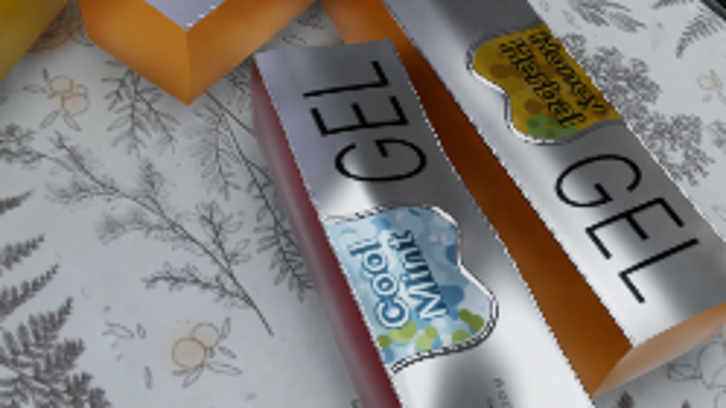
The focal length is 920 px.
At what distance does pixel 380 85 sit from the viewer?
0.294m

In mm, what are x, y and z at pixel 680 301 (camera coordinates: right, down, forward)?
(90, 28, 259)

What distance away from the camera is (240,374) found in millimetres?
270

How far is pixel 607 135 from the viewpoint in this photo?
293 millimetres

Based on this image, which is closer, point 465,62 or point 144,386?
point 144,386

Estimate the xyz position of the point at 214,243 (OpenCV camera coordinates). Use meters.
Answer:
(-0.048, 0.013, 0.295)

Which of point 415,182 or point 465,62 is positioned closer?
point 415,182

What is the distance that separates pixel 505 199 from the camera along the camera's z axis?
0.284 m

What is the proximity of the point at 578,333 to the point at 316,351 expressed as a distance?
79 mm

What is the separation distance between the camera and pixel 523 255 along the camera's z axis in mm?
285

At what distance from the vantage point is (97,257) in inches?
11.27

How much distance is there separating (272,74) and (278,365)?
0.297 feet

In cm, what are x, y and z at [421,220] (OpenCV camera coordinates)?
(1.7, 0.5, 26.3)

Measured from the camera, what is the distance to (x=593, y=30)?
0.379 metres

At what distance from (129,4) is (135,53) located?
0.071 feet

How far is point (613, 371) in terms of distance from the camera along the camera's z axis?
0.264 meters

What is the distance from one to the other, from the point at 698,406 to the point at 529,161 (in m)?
0.093

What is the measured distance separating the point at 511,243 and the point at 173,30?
130 millimetres

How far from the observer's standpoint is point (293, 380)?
0.271 metres

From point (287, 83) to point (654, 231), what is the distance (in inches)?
4.75
